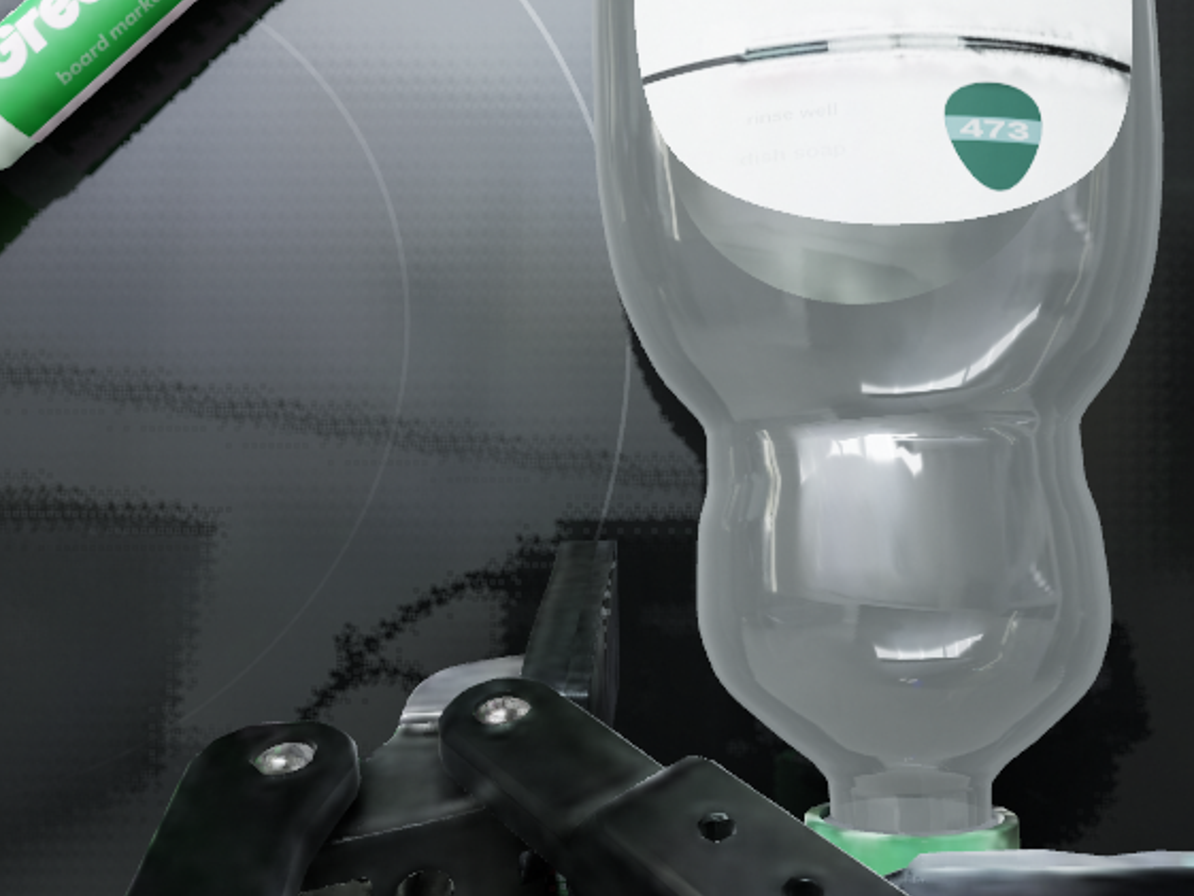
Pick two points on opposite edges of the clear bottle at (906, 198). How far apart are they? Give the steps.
Real size ~ 8.3 cm
Endpoints: (600, 198), (1161, 198)
Apparent size = 1161 - 600 = 561 px
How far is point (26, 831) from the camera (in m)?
0.188
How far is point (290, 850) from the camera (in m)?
0.091
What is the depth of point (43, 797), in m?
0.189
